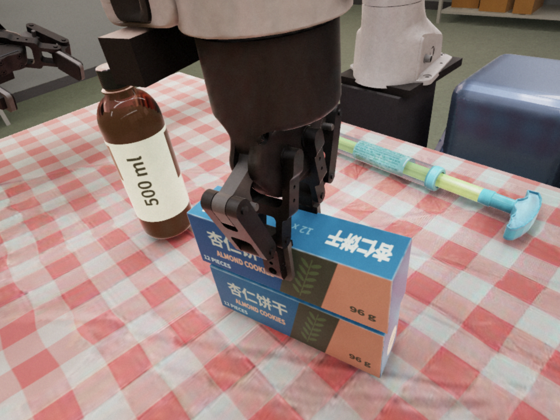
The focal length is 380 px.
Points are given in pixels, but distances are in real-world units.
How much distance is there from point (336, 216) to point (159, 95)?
596 mm

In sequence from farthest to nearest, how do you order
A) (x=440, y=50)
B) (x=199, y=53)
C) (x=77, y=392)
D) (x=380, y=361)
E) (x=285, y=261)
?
(x=440, y=50)
(x=77, y=392)
(x=380, y=361)
(x=285, y=261)
(x=199, y=53)

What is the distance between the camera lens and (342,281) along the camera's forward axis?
0.839 ft

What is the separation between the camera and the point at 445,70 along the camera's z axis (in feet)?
2.537

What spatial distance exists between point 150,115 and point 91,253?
198 millimetres

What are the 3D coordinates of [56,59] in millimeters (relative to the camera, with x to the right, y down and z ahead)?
(-275, -186, 468)

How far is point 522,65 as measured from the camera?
27.39 inches

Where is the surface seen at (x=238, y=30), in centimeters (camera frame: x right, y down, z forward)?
(-1.7, -7.5, 15.8)

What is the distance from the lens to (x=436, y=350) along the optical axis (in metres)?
0.322

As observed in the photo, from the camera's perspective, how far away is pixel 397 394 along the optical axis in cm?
29.7

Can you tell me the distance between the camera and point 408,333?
1.106ft

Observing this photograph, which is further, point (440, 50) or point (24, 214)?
point (440, 50)

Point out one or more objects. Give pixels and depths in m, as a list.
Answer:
- brown drink bottle (137,141): 0.382 m
- water blaster (520,217): 0.406 m

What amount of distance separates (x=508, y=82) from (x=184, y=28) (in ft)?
2.136

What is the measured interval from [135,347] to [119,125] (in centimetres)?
21.2

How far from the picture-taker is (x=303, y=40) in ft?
0.557

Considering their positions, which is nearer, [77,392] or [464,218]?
[77,392]

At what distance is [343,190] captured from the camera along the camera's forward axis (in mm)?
510
